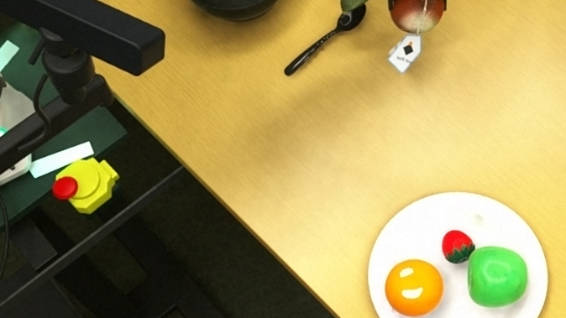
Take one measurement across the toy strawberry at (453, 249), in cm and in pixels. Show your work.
Physical size ≈ 4.2 cm
Endpoints: (447, 260), (465, 233)
Size in the image = sqrt((465 - 447)^2 + (260 - 233)^2) = 32 px
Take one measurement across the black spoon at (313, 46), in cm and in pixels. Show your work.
Physical size ≈ 14.8 cm
Endpoints: (284, 68), (366, 7)
Size in the image = sqrt((366 - 284)^2 + (68 - 7)^2) = 102 px
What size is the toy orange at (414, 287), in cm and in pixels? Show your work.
Physical size ≈ 7.4 cm
Endpoints: (384, 287), (444, 287)
Size in the image = 444 - 384 = 60 px
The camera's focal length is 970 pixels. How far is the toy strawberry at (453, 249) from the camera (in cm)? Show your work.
Depth = focal length * physical size / size in the image = 970 * 4.2 / 32 = 127.3 cm
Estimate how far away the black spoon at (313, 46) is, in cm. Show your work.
Depth = focal length * physical size / size in the image = 970 * 14.8 / 102 = 140.7 cm
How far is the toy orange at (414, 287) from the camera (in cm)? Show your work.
Depth = focal length * physical size / size in the image = 970 * 7.4 / 60 = 119.6 cm
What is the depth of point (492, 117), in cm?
133.5
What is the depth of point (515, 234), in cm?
125.6
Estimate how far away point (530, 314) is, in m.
1.21
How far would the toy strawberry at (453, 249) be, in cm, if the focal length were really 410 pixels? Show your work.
Depth = focal length * physical size / size in the image = 410 * 4.2 / 32 = 53.8 cm
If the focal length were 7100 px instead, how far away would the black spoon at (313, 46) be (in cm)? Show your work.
Depth = focal length * physical size / size in the image = 7100 * 14.8 / 102 = 1030.2 cm
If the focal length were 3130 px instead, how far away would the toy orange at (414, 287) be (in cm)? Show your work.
Depth = focal length * physical size / size in the image = 3130 * 7.4 / 60 = 386.0 cm
